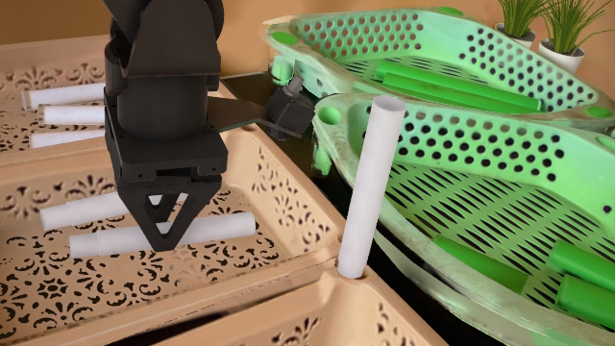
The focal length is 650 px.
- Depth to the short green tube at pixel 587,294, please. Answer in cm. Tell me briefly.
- I'd estimate 48.3 cm.
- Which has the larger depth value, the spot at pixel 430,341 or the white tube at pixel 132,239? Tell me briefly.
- The white tube at pixel 132,239 is deeper.
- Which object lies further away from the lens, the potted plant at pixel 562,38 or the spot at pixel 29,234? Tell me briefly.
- The potted plant at pixel 562,38, it's more distant.
